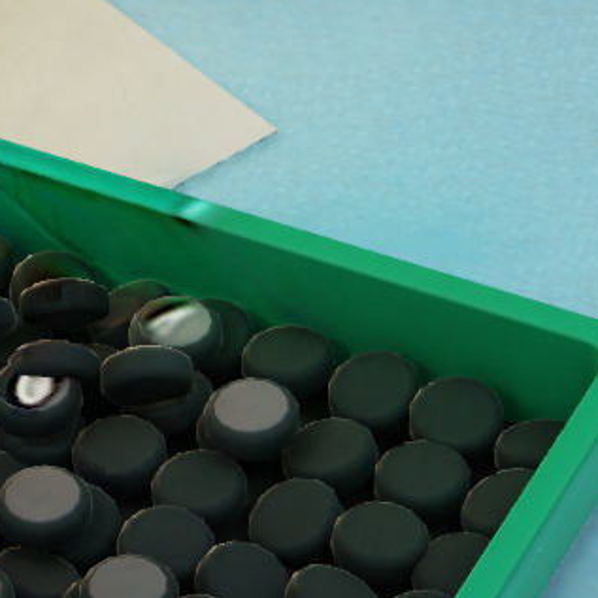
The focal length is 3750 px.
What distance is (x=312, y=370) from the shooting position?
174.6 cm

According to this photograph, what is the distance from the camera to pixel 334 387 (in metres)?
1.74

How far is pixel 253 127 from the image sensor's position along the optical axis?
76.31 inches

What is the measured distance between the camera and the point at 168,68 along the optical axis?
1.98m

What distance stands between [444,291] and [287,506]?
125 millimetres

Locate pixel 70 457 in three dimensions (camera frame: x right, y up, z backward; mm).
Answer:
(-105, -73, -1724)

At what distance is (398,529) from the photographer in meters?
1.67

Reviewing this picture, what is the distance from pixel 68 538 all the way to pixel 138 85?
1.236 feet

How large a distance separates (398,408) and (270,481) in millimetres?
68

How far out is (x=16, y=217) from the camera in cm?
182.4

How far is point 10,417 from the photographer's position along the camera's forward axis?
171.0cm

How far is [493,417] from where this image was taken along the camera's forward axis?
1.72 metres

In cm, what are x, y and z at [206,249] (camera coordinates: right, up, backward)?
(-4.4, 2.3, -177.5)

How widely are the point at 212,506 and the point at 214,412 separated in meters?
0.05
